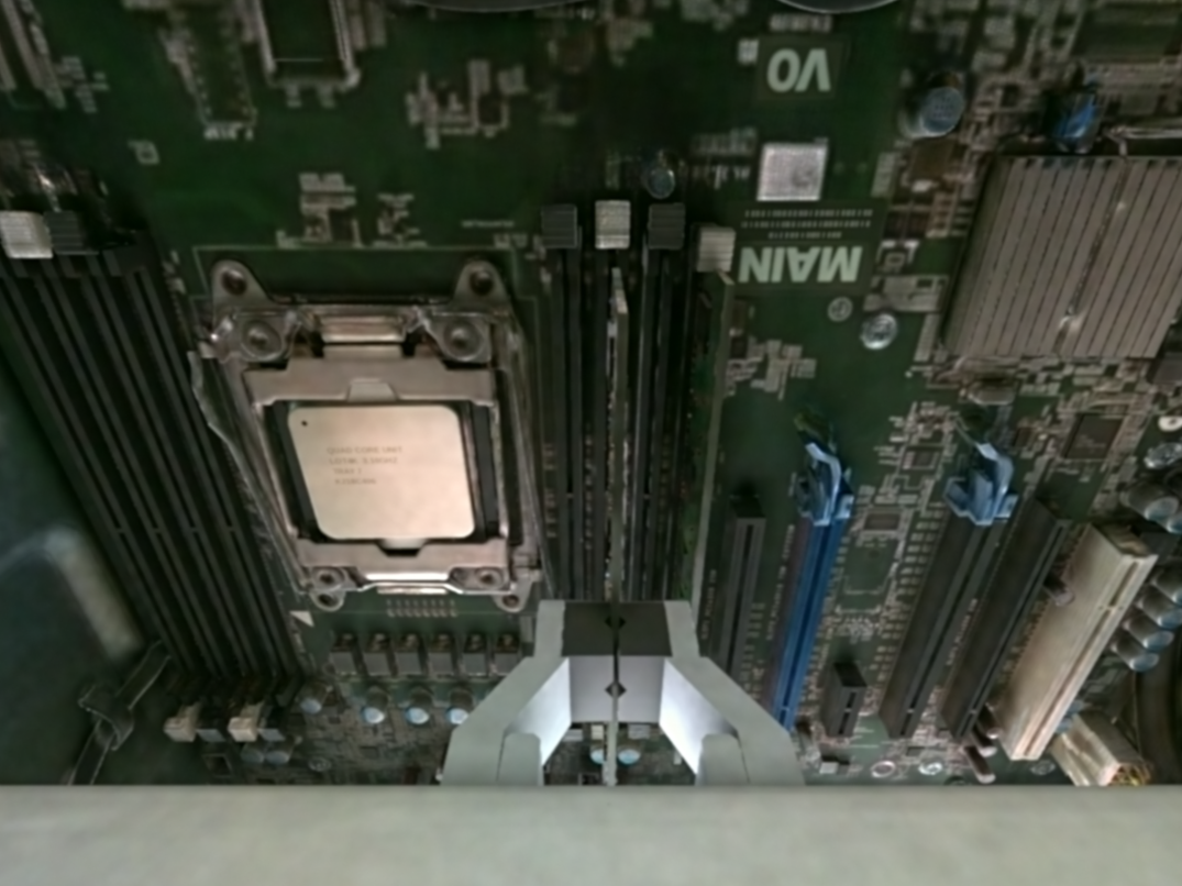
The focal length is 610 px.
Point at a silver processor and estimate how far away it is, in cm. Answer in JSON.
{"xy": [382, 438], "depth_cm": 15.1}
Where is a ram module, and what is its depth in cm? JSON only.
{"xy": [618, 438], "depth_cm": 9.7}
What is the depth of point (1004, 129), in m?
0.124
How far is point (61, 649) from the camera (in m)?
0.170
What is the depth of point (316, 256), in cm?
13.7
